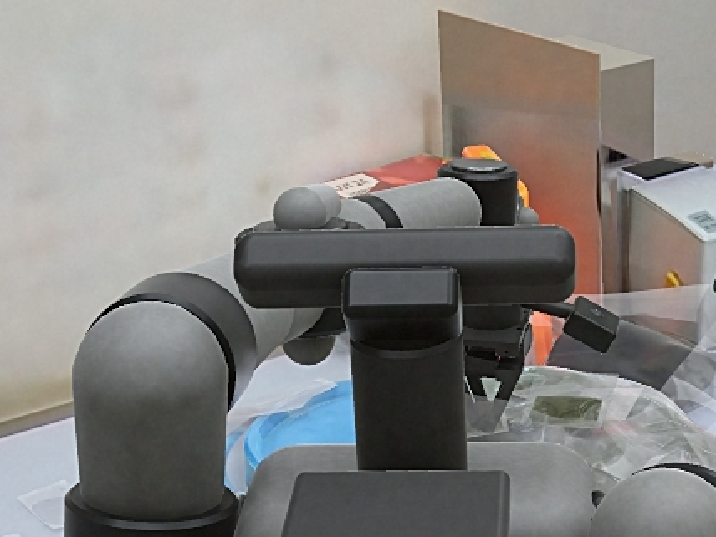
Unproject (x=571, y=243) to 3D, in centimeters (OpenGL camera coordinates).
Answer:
(11.0, 1.3, -103.0)

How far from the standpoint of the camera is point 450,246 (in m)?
1.031

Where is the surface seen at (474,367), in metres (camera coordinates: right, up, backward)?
(0.097, -0.082, -1.657)

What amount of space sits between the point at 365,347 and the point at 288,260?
6.0 cm

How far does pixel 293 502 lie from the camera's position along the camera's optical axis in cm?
98.2

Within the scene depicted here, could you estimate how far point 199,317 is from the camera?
107.1 cm

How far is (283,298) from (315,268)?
0.095 feet

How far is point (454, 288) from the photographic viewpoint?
1.013 m

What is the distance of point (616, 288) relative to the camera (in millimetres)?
2389

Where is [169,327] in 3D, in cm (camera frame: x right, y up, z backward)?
(-9.8, -3.1, -104.4)

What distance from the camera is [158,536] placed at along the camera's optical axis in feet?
3.455

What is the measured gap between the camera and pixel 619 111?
2.316 metres

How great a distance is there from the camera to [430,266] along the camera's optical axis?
3.374 feet

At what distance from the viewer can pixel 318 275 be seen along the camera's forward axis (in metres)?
1.035
